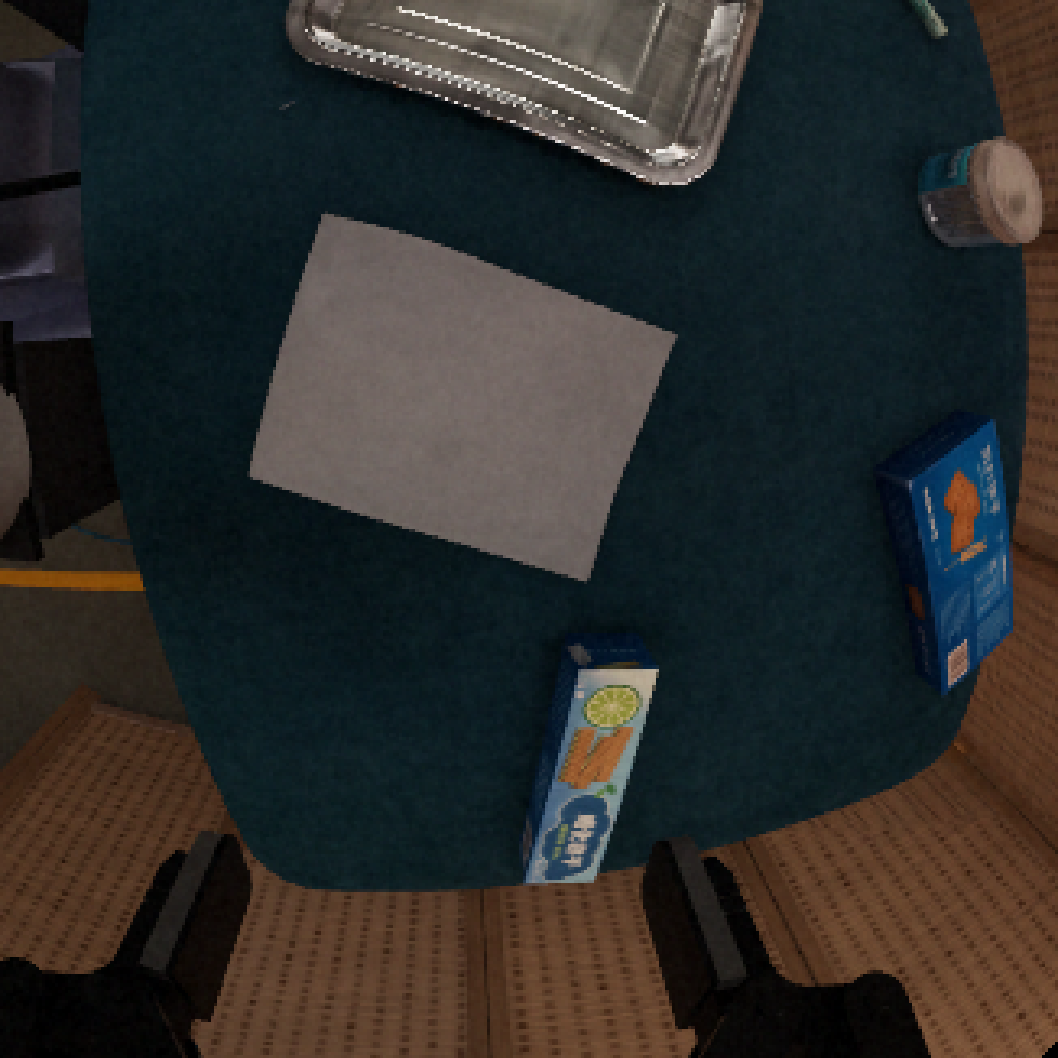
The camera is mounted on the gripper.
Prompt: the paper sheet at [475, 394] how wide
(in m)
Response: 0.209m.

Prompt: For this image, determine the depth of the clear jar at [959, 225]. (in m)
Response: 0.266m.

